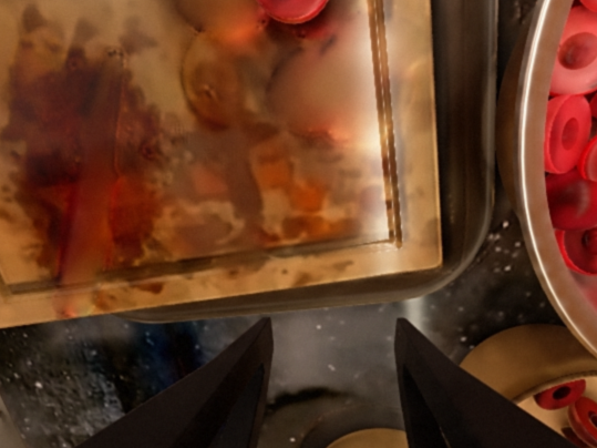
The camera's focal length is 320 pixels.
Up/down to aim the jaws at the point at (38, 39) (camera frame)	up
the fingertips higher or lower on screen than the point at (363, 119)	lower
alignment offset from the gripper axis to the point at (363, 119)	right: 1.5 centimetres, then up: 6.2 centimetres
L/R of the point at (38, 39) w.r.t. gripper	left
